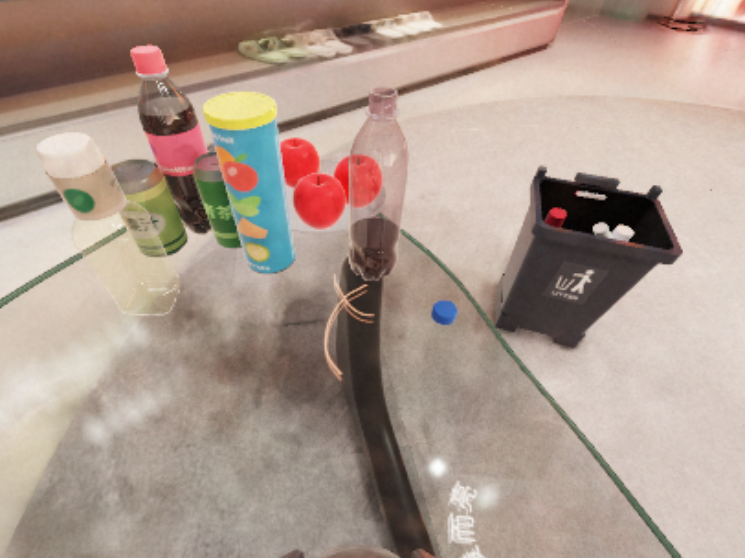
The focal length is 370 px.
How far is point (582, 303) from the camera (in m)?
0.788
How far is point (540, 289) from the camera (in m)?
0.798
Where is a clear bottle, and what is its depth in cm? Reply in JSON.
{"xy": [375, 197], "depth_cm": 38.8}
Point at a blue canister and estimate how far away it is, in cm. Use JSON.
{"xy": [248, 197], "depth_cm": 40.9}
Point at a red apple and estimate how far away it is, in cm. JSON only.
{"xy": [322, 197], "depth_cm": 50.0}
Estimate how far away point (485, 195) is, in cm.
134.6
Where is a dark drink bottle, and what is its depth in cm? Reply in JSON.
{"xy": [175, 129], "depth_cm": 43.0}
